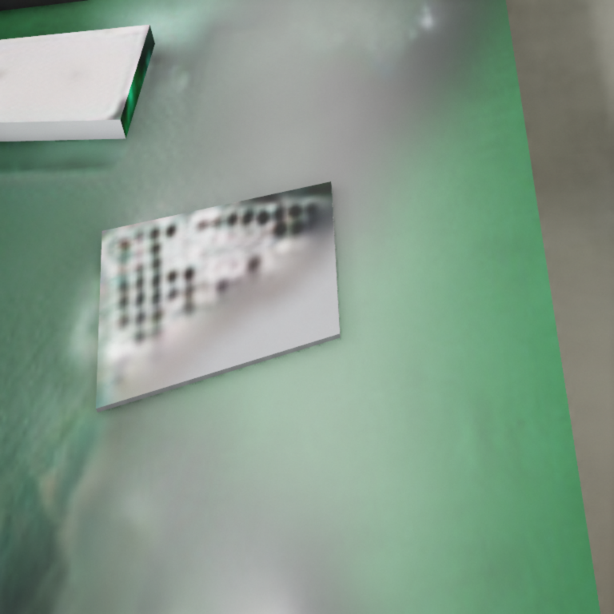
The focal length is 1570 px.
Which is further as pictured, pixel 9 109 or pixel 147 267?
pixel 9 109

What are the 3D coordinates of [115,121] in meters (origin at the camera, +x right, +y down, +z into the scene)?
(-0.103, -0.100, 0.845)

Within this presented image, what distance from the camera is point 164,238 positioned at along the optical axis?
0.796m

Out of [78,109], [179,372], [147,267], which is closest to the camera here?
[179,372]

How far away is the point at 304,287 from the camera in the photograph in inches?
29.98

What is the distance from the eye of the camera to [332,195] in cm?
80.4

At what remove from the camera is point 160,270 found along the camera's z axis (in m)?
0.782

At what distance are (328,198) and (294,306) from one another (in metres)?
0.073

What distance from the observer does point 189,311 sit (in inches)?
29.97

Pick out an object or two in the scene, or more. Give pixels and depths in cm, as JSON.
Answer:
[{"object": "white slab", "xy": [110, 65], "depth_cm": 87.4}]

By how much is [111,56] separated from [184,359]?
0.724ft

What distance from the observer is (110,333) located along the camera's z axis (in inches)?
29.87

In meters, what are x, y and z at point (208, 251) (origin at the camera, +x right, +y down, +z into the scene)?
(-0.049, -0.028, 0.786)

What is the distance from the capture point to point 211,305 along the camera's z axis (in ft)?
2.499

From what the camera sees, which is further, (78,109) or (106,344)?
(78,109)

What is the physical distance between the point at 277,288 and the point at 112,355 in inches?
3.39

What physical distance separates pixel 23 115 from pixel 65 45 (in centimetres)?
5.9

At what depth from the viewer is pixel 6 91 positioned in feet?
2.858
